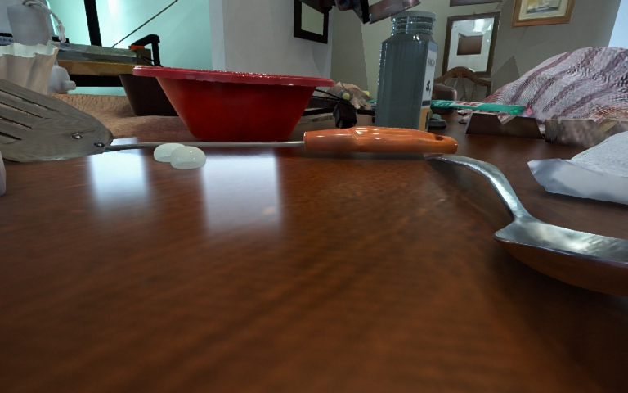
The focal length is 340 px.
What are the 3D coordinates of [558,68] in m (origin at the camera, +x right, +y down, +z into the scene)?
(0.315, -0.165, 0.435)

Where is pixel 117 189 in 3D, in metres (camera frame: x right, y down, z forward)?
(-0.079, -0.003, 0.135)

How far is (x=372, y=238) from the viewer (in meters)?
0.100

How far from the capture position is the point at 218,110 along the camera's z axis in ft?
0.730

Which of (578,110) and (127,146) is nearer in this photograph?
(127,146)

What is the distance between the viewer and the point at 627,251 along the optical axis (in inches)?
3.27

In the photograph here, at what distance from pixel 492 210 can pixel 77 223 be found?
0.142m

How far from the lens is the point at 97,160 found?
0.181 metres

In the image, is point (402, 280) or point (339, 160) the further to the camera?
point (339, 160)

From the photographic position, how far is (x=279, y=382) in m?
0.050

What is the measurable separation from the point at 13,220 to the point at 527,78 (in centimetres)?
54.4

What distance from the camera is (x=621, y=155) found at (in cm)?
15.8

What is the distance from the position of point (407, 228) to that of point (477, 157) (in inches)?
5.89

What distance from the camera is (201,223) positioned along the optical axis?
0.106 metres

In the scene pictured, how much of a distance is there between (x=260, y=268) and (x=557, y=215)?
11.2 centimetres

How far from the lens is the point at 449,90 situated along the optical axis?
599mm

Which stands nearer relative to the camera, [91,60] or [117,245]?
[117,245]
